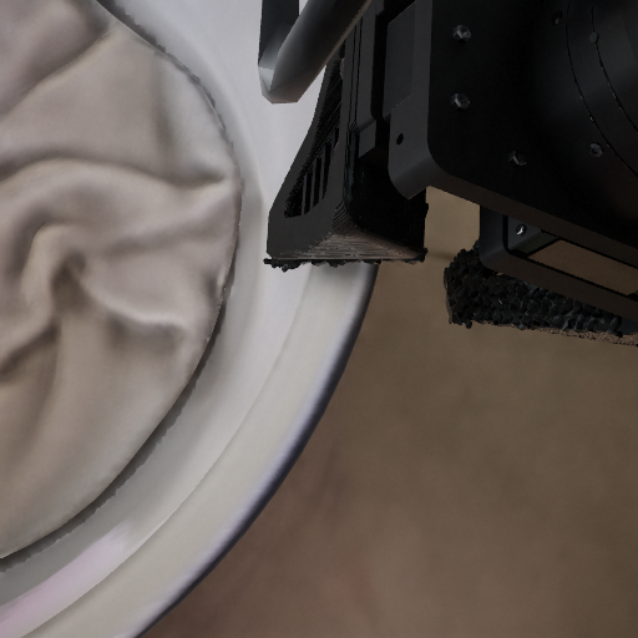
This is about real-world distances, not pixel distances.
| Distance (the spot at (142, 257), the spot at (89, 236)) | 22 mm. |
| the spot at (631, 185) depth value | 238 mm. |
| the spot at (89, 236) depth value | 424 mm. |
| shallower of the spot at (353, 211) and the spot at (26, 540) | The spot at (353, 211). |
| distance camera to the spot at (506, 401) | 426 mm. |
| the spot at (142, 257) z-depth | 417 mm. |
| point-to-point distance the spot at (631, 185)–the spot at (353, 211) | 56 mm. |
